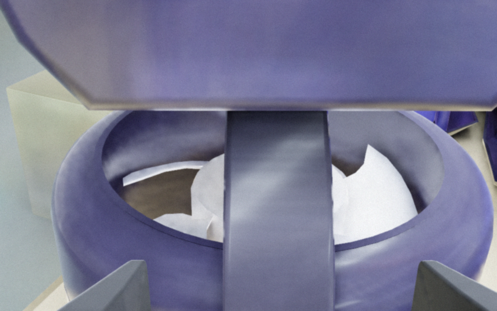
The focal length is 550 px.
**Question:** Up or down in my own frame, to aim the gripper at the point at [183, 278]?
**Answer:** down

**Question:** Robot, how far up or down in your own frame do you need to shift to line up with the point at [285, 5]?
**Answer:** up by 4.9 centimetres

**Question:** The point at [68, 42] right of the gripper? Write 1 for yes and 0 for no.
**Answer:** 0

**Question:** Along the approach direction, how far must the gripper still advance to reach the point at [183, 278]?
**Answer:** 3.6 centimetres

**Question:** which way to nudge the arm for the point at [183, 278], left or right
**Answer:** left

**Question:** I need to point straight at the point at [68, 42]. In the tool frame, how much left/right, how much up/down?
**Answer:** left by 3.5 centimetres, then up by 4.3 centimetres

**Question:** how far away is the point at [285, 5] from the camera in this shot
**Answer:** 8.6 centimetres

